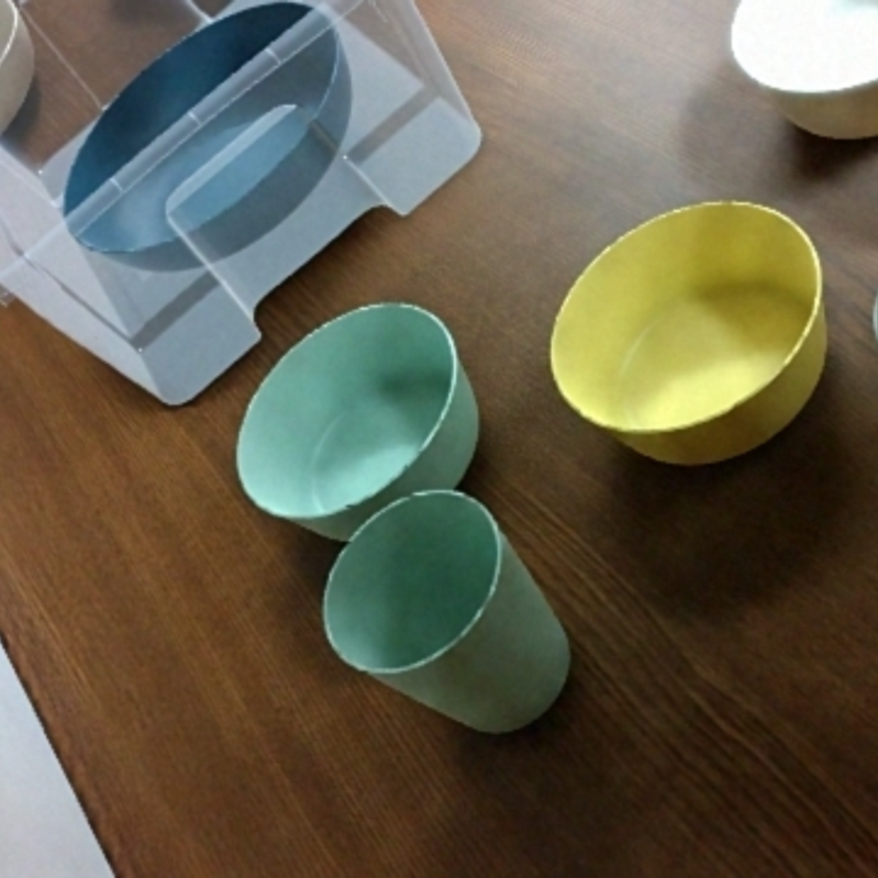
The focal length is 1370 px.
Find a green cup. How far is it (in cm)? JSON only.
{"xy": [418, 598], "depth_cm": 56.0}
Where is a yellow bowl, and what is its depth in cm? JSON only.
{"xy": [713, 281], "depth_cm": 62.5}
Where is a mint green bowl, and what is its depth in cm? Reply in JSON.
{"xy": [396, 403], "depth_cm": 68.8}
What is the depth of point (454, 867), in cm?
53.1
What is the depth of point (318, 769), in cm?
58.8
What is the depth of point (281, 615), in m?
0.65
